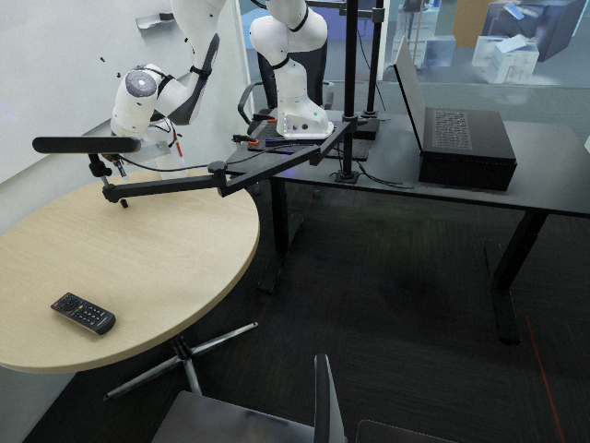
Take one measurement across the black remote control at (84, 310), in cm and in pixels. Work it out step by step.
Real size ≈ 5.3 cm
Edge pixels: (78, 323), (89, 301)
Size in pixels = √((89 − 78)² + (323 − 301)²) = 25 px
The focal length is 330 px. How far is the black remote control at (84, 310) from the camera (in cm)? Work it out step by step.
Depth = focal length × real size ÷ size in pixels = 330 × 5.3 ÷ 25 = 70.0 cm
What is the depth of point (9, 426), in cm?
112.8
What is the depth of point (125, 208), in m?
1.057
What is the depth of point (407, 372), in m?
1.288
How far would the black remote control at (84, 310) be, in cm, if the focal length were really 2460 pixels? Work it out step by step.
Depth = focal length × real size ÷ size in pixels = 2460 × 5.3 ÷ 25 = 521.5 cm
